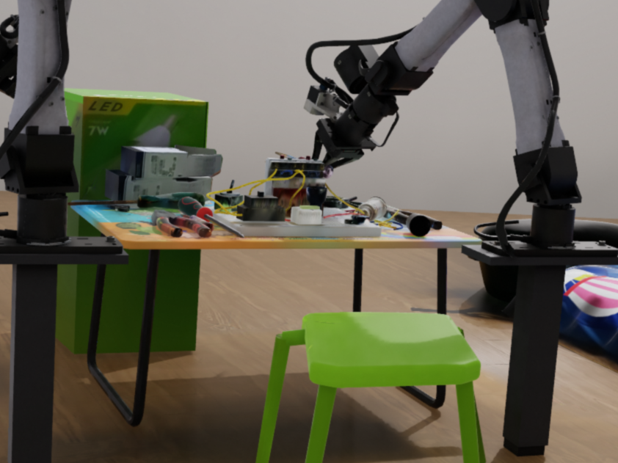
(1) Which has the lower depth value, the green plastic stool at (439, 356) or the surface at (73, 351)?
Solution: That would be the green plastic stool at (439, 356).
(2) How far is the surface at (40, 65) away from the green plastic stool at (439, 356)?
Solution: About 2.0 feet.
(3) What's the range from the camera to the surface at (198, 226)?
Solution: Estimated at 6.1 feet.
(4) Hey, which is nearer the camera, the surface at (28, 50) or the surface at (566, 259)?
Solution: The surface at (28, 50) is closest.
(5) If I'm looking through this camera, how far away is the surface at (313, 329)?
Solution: I'd estimate 5.3 feet.
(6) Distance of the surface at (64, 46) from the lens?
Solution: Maybe 5.0 feet.
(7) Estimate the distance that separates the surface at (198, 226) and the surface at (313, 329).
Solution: Around 1.1 feet.
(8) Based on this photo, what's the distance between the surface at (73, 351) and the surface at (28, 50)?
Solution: Looks like 2.7 feet.
